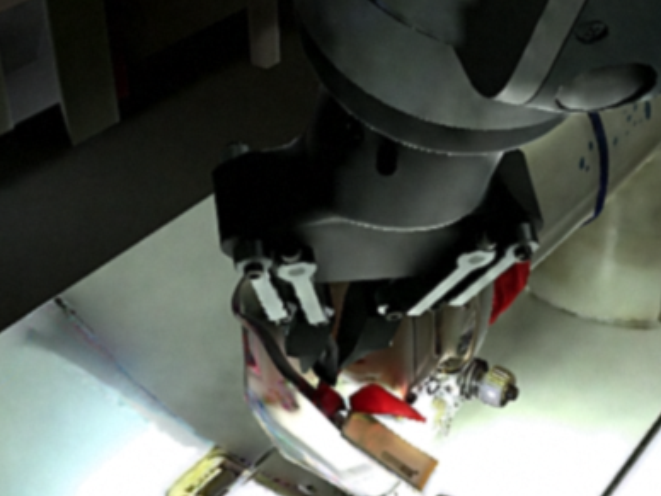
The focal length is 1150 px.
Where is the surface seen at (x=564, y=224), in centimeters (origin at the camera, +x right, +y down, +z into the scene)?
(12.3, -1.2, 60.1)

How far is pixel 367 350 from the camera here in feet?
1.287

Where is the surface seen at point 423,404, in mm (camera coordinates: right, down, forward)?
(44, 74, 540)

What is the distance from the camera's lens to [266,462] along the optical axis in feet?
2.259

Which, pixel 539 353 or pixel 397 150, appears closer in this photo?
pixel 397 150

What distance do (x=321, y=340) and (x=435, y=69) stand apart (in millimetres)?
174

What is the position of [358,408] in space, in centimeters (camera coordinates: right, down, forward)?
(1.2, 7.0, 49.9)

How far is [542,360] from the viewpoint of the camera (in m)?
0.759

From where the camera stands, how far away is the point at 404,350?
0.502 m

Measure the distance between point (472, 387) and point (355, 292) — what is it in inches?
7.52

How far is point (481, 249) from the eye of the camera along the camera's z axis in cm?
32.1

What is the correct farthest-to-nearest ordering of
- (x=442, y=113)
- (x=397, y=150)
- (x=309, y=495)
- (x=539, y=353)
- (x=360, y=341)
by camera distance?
(x=539, y=353) > (x=309, y=495) > (x=360, y=341) > (x=397, y=150) > (x=442, y=113)

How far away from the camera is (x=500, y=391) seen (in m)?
0.547

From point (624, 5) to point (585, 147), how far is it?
0.446m

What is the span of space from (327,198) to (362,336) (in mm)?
97

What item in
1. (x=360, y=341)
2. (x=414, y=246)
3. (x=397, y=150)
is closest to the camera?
(x=397, y=150)

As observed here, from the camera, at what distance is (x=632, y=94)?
0.192 meters

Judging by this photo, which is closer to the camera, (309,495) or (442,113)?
(442,113)

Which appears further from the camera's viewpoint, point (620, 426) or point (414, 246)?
point (620, 426)

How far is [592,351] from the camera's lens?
30.14 inches

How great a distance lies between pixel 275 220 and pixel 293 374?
8.66 inches

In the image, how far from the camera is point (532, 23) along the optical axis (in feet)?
0.566

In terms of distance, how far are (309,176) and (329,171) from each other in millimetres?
13
